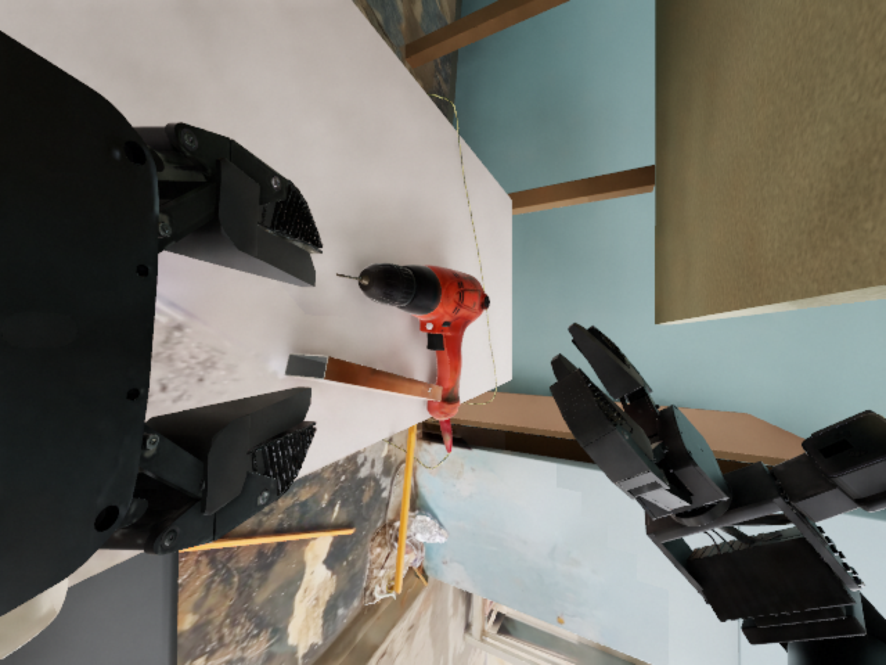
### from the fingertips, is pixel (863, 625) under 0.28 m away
No.

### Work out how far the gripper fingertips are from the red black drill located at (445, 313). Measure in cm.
That's about 22.9 cm.

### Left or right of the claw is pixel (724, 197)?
Confirmed: right.

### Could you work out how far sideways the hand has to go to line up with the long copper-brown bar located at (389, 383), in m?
Roughly 0.013 m right for the long copper-brown bar located at (389, 383).

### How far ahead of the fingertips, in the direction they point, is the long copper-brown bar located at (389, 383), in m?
Something like 0.135 m.

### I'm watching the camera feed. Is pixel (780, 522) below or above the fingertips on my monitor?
In the frame, pixel (780, 522) is below the fingertips.

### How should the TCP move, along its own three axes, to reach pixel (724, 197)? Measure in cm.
The TCP reaches pixel (724, 197) after a tool-frame translation of 35.7 cm right, 14.8 cm up and 17.9 cm forward.

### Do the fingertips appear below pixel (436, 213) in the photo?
Yes.

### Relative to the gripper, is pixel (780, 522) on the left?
No.

